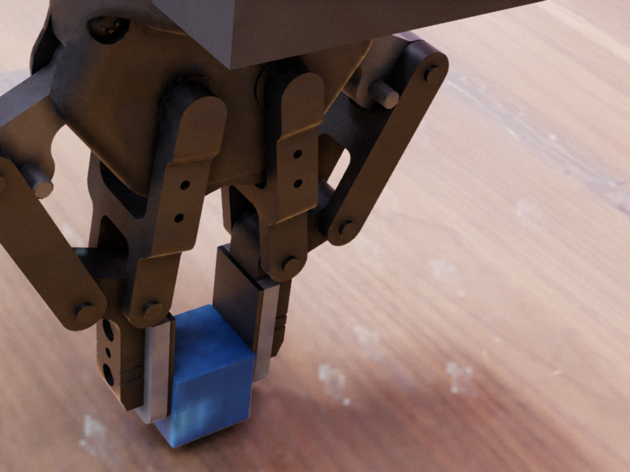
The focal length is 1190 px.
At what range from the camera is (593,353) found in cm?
38.7

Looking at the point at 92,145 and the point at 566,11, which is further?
the point at 566,11

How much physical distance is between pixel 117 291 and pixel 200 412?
52mm

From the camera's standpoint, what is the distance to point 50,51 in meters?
0.26

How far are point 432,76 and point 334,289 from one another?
11.5 cm

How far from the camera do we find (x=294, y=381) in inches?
14.25

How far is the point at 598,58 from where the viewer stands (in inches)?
22.17

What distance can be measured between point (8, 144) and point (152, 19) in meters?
0.04

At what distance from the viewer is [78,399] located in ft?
1.14

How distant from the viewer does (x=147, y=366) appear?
1.018 ft

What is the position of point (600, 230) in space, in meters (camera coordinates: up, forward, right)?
(0.002, 0.446, 0.107)

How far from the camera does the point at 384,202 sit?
44.6 cm

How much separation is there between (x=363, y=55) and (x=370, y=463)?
0.391 ft

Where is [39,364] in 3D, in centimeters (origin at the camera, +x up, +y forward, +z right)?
(-3.9, 35.7, -8.3)

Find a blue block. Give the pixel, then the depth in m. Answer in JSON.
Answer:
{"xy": [212, 362], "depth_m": 0.322}

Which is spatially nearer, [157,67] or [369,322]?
[157,67]

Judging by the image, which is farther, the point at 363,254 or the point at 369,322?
the point at 363,254

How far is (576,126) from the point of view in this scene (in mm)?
508
